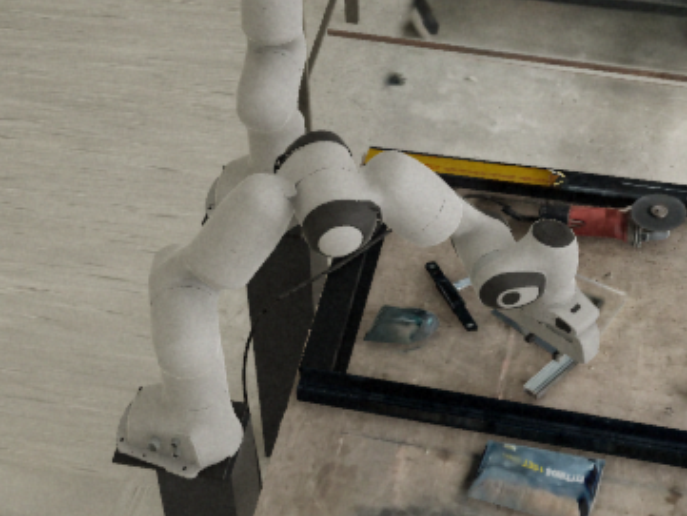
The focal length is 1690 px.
In this photo, does the red angle grinder @ (602, 223) lie less than 5 m from the point the shot was taken from? Reply YES or NO.
=> YES
In this photo, does the spot at pixel (332, 339) lie less than 4 m from the point the shot was taken from? Reply YES or NO.
=> YES
In this photo, does the spot at pixel (263, 98) lie less than 4 m from the point the shot was taken from? Reply YES or NO.
=> YES
In this photo, does the spot at pixel (623, 191) lie less than 1.9 m from the point the shot was taken from? Reply YES or NO.
=> NO
In this photo, does the spot at pixel (549, 233) lie less than 4.1 m from the point the shot was taken from? Reply YES or NO.
=> YES
In this photo, does the spot at pixel (590, 65) lie less than 2 m from the point the shot was taken from? Reply YES or NO.
=> NO
Report the depth value at the spot at pixel (581, 473). Answer in meters. Tell me briefly.
=> About 2.9 m from the camera.
Could you estimate how far the spot at pixel (510, 297) is from the camera? Answer in meters. Tell me briefly.
=> The spot at pixel (510, 297) sits about 2.8 m away.
